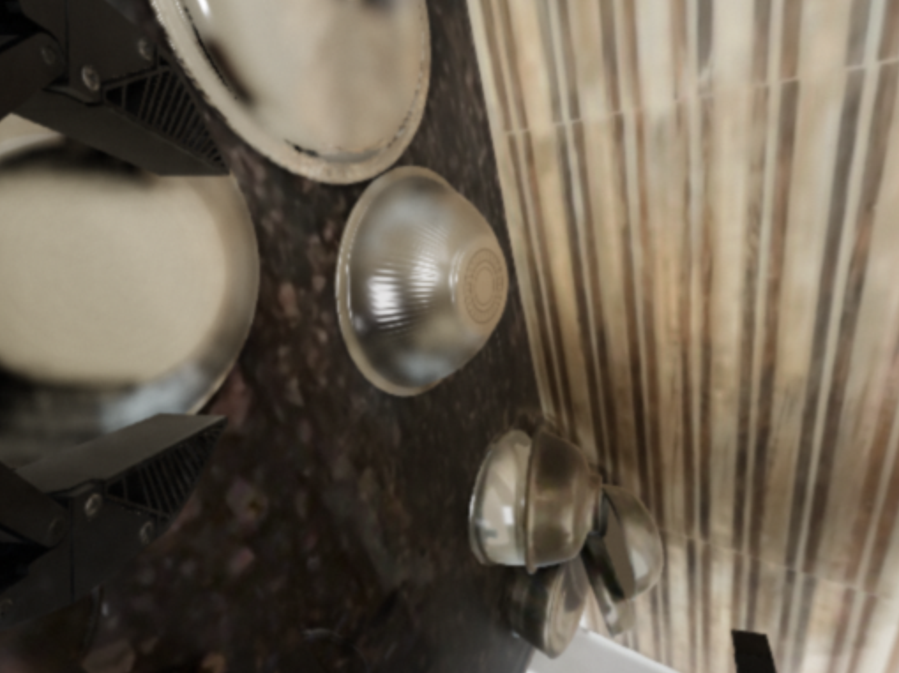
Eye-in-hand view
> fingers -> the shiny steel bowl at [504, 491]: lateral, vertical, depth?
150 millimetres to the right / 197 millimetres down / 295 millimetres forward
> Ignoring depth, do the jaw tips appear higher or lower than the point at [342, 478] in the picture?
Higher
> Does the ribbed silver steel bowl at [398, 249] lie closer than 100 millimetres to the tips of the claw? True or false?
False
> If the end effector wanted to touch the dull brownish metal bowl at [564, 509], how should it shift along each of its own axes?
208 millimetres to the right / 209 millimetres down / 286 millimetres forward
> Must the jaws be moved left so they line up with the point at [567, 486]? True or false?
False
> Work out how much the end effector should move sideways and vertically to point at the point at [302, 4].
14 millimetres to the right / 159 millimetres up
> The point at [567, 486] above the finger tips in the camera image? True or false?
False
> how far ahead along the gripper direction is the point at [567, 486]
294 millimetres
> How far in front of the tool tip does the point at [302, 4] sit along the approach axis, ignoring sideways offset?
78 millimetres
